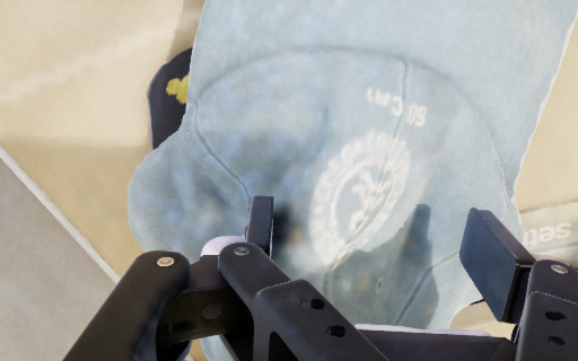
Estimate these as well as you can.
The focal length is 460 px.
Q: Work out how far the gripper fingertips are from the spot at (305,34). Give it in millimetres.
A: Around 72 millimetres.
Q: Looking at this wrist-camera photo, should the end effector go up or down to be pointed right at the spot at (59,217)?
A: Down.
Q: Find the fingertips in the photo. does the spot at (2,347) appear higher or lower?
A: Lower.
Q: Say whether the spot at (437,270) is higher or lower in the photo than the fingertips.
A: Lower.
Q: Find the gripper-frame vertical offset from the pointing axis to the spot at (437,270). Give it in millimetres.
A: Down 32 millimetres.
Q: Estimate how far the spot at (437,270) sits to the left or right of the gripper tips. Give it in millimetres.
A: Right 35 millimetres.
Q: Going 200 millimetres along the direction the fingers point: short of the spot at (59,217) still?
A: No.
